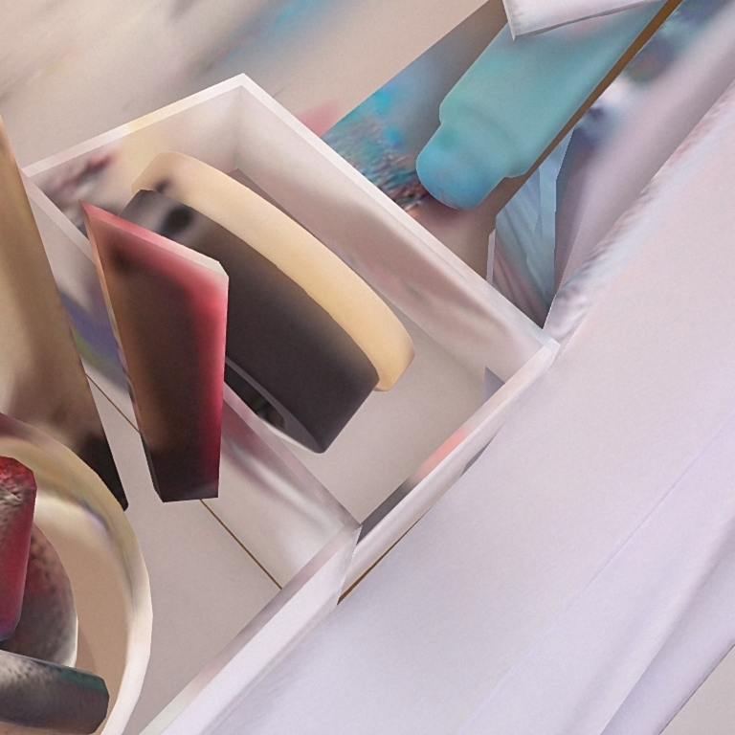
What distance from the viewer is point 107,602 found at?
47.5cm

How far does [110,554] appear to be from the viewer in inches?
17.94

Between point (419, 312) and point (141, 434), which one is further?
point (419, 312)

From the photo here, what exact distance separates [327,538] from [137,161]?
0.13 meters

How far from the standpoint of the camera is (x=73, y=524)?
470 millimetres

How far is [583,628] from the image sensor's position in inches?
19.53

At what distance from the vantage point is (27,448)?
452mm

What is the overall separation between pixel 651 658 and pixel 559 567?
32 mm

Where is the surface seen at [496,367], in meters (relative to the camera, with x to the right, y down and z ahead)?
(0.035, 0.000, 0.541)

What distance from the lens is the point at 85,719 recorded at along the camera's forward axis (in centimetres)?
41.5

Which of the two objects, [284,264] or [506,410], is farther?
[506,410]

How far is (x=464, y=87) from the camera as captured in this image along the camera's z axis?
56.4cm

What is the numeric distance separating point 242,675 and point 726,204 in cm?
19.2

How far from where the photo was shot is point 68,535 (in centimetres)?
47.8

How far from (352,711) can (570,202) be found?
0.552ft

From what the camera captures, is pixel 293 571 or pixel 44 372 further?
pixel 293 571

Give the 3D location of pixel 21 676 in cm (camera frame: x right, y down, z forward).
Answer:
(-6.9, 6.2, 40.0)
